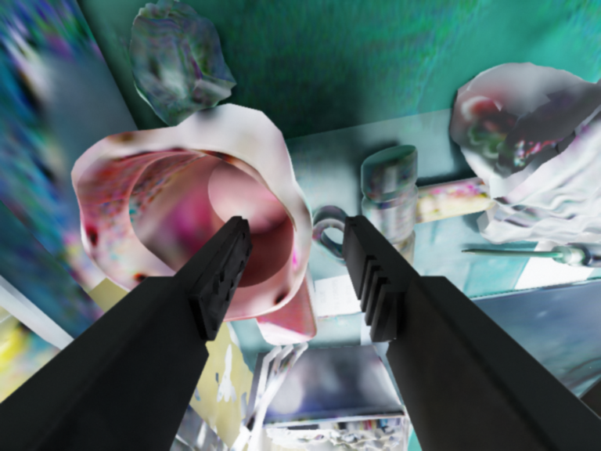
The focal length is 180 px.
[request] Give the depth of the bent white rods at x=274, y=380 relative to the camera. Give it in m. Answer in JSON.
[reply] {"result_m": 0.153}
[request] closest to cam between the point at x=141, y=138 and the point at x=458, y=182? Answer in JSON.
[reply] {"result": "point at x=141, y=138"}
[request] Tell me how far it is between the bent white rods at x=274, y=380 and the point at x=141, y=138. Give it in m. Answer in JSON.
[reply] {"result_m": 0.186}
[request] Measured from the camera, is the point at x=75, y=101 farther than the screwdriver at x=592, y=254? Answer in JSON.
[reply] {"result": false}
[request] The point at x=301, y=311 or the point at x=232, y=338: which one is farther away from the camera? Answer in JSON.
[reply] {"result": "point at x=232, y=338"}
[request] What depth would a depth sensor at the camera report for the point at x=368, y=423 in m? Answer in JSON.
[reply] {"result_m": 0.160}
